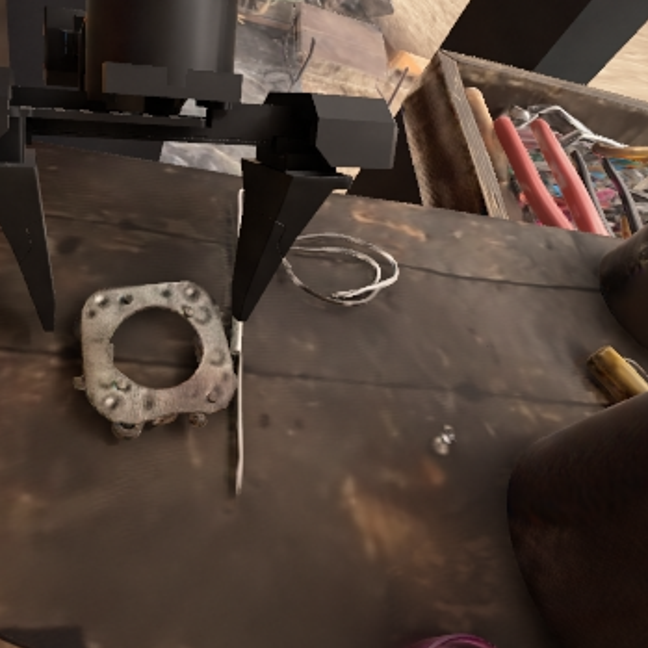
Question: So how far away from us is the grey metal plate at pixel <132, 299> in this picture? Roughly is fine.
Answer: 24 centimeters

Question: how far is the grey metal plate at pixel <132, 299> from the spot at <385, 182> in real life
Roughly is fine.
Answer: 81 centimeters

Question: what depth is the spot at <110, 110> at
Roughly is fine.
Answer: 27 centimeters

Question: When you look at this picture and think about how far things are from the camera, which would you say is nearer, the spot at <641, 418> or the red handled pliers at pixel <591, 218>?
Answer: The spot at <641, 418>

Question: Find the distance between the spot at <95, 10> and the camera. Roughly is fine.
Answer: 18 centimeters

